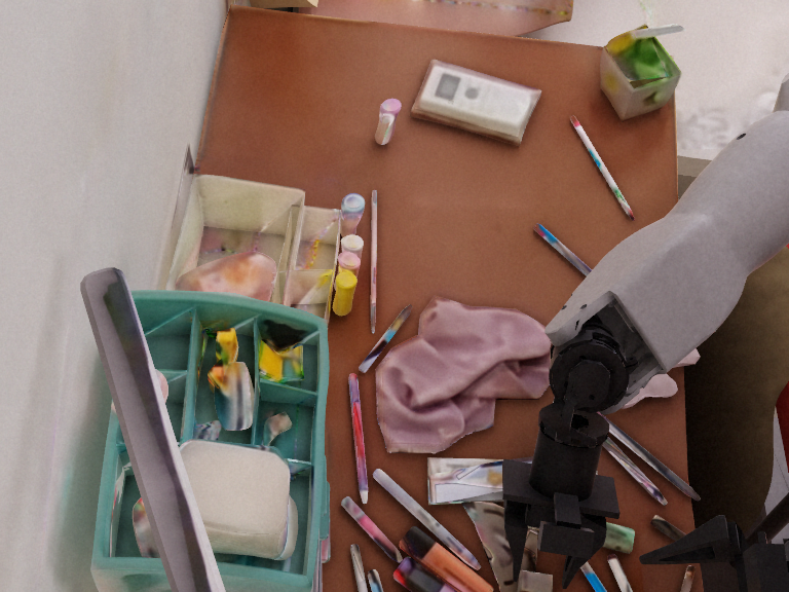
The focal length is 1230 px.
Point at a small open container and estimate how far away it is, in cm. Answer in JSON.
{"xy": [653, 71], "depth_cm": 142.6}
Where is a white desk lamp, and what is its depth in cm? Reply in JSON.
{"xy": [139, 394], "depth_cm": 80.5}
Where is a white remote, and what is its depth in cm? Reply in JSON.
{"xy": [443, 103], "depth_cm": 141.8}
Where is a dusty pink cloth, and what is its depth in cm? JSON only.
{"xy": [438, 370], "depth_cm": 125.4}
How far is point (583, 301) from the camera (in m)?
1.05
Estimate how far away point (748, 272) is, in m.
1.09
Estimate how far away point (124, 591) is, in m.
0.93
